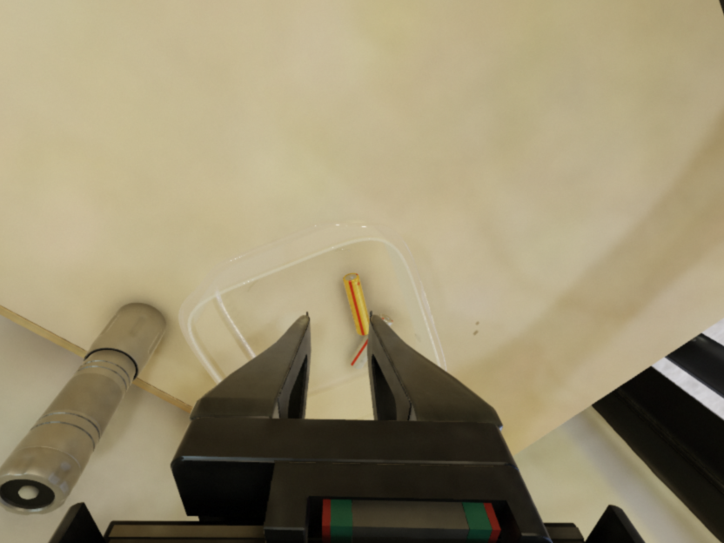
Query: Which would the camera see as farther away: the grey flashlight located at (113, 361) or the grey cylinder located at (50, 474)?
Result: The grey flashlight.
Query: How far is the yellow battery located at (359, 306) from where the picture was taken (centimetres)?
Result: About 22.1 cm.
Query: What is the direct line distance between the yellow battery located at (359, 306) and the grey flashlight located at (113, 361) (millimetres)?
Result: About 138 mm.
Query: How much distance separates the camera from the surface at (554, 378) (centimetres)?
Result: About 30.8 cm.
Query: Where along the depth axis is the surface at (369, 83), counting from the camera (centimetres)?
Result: About 17.3 cm.
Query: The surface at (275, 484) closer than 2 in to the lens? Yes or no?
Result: No.
